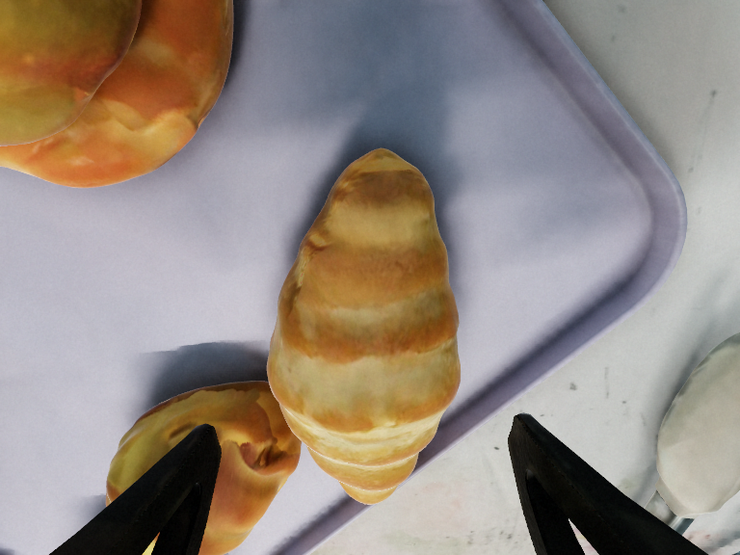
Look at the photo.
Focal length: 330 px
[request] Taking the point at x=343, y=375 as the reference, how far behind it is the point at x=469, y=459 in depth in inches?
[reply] 2.9 inches
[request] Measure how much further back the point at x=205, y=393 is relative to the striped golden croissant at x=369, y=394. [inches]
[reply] 1.6 inches
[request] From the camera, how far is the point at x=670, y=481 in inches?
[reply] 5.9 inches
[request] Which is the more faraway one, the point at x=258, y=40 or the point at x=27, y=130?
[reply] the point at x=258, y=40
